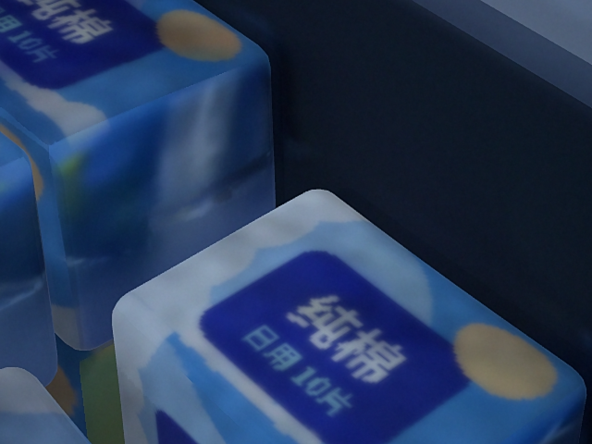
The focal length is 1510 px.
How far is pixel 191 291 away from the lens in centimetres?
41.5

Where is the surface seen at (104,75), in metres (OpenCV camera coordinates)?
(-0.056, -0.043, 0.441)

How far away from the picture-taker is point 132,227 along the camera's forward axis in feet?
1.49

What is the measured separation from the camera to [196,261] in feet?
1.39

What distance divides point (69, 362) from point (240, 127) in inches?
3.67

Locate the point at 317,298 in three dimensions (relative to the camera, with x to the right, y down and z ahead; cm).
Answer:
(0.6, 2.1, 41.2)

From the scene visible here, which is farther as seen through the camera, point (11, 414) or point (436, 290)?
point (436, 290)

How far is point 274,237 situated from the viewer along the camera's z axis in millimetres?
431

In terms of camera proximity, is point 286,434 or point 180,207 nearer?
point 286,434

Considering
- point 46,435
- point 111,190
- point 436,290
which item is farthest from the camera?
point 111,190

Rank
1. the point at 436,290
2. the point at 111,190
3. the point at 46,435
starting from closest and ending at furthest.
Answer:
the point at 46,435 < the point at 436,290 < the point at 111,190

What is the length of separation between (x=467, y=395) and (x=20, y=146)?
0.14 metres

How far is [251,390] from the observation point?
0.39 meters

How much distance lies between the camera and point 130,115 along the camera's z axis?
433mm

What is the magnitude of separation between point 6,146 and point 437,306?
0.12 meters

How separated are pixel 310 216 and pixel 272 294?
3.4 centimetres

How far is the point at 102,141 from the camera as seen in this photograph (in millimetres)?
429

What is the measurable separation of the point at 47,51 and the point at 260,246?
0.09 m

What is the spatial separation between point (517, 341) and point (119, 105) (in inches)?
5.16

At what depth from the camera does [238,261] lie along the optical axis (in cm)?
42.4

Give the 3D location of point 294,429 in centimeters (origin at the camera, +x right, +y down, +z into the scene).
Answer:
(0.0, 5.2, 37.7)

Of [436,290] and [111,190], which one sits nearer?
[436,290]

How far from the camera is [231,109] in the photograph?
45.6 cm
